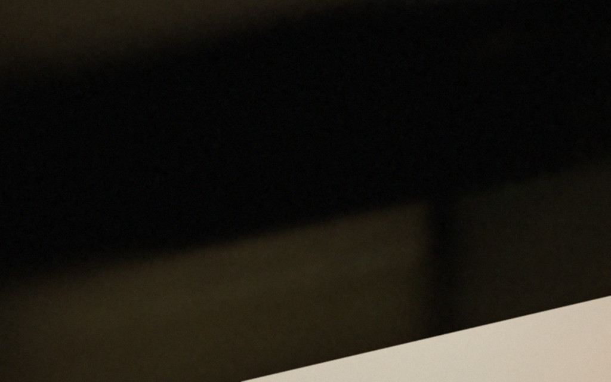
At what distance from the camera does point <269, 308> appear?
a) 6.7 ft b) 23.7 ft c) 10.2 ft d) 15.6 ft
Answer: d)
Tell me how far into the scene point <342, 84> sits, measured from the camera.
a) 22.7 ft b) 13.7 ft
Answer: b)
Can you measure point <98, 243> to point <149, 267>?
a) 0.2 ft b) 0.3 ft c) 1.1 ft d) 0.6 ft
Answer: d)
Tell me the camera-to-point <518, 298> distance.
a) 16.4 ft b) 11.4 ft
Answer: a)
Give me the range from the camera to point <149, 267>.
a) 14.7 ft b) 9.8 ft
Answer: a)
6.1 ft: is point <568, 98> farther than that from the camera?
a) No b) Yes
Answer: b)
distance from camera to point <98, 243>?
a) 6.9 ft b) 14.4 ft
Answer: b)
